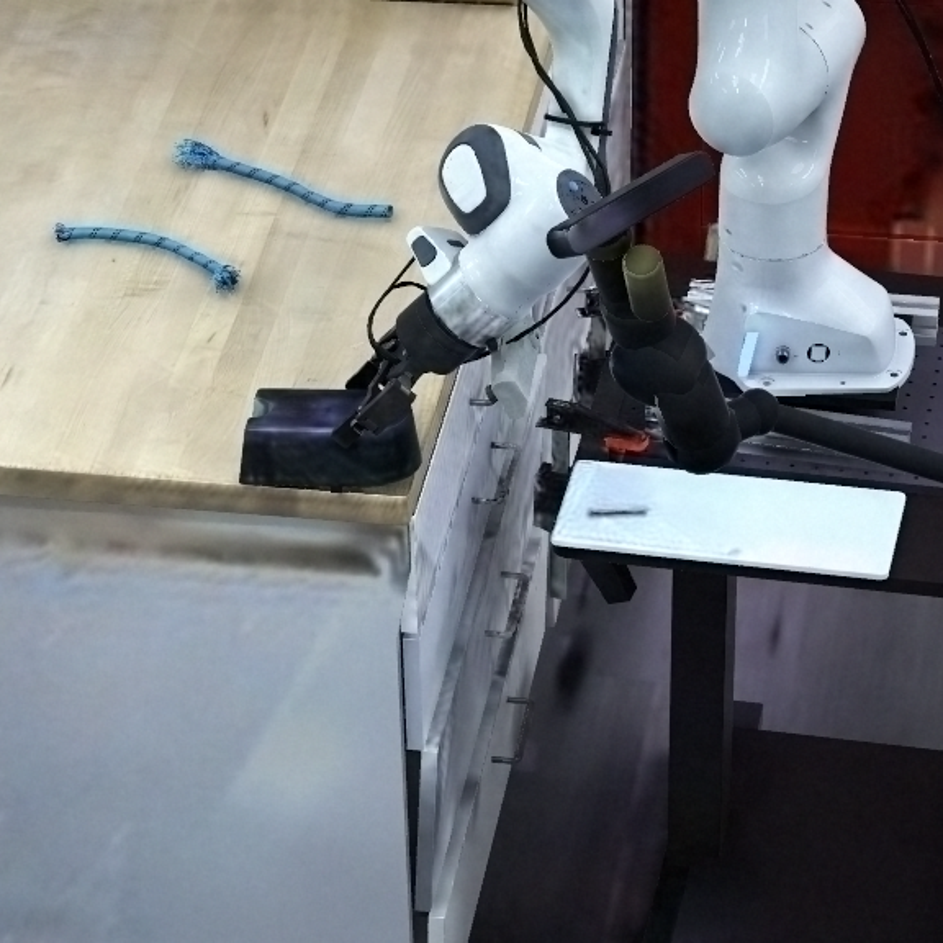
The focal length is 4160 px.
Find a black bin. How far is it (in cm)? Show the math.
Location: (302, 431)
Opposite edges: (244, 438), (418, 443)
Size in pixels = sqrt((418 - 244)**2 + (443 - 438)**2) = 174 px
Actual size ~ 17.0 cm
Depth = focal length * actual size / size in pixels = 4160 * 17.0 / 174 = 406.4 cm
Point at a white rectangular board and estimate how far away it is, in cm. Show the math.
Location: (637, 513)
Opposite edges: (561, 502), (896, 536)
Size in pixels = sqrt((896 - 561)**2 + (536 - 502)**2) = 337 px
Actual size ~ 34.0 cm
Depth = focal length * actual size / size in pixels = 4160 * 34.0 / 337 = 419.7 cm
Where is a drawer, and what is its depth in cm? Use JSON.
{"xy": [433, 526], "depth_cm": 421.6}
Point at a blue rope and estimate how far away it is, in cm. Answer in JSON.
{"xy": [249, 172], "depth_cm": 455.6}
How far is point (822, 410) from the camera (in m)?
4.353
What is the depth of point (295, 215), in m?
4.494
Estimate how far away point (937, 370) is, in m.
4.408
